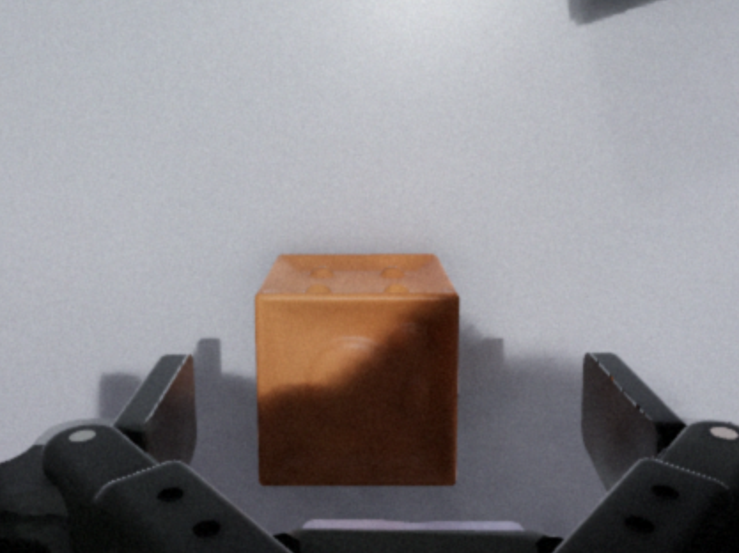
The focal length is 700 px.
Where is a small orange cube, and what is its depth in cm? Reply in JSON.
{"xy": [323, 378], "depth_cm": 18.8}
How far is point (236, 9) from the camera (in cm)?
22.5
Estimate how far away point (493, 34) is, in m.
0.226
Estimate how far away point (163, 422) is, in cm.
12.9
